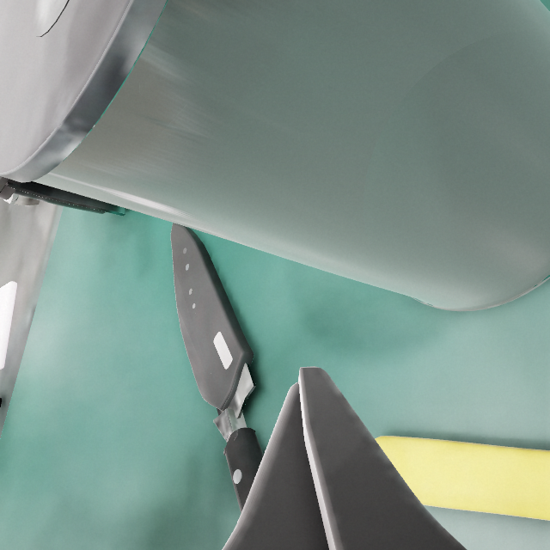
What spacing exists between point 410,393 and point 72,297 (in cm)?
39.9

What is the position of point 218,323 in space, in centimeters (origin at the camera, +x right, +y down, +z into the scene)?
(-3.4, 2.9, 37.9)

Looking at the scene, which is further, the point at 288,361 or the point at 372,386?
the point at 288,361

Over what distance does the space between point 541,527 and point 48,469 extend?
43.6cm

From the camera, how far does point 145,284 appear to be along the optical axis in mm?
481

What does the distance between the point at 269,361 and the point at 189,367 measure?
80 millimetres

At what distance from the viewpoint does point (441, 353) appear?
0.265 metres

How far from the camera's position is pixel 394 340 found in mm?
286

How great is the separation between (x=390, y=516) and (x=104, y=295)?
1.675 feet

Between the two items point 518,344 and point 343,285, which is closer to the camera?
point 518,344

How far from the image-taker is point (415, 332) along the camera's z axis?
0.278 metres

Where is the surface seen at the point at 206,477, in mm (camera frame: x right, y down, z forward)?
(-40, 118, 368)

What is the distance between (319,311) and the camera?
32.8cm

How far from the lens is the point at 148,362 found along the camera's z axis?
45.1 centimetres

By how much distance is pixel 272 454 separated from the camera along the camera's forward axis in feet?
0.200

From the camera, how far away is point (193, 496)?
14.70 inches

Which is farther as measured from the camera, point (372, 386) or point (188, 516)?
point (188, 516)

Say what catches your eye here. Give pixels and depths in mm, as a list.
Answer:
- knife [232,388]: 353 mm
